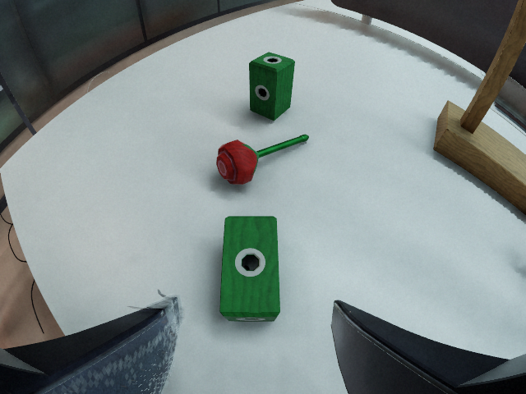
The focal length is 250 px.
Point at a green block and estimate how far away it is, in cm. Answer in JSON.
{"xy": [242, 301], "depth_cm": 11.0}
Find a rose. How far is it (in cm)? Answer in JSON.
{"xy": [237, 166], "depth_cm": 15.9}
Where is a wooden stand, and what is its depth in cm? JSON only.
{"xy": [453, 129], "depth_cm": 18.6}
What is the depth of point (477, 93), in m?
0.162
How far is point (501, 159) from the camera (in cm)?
16.9
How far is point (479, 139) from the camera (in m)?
0.183
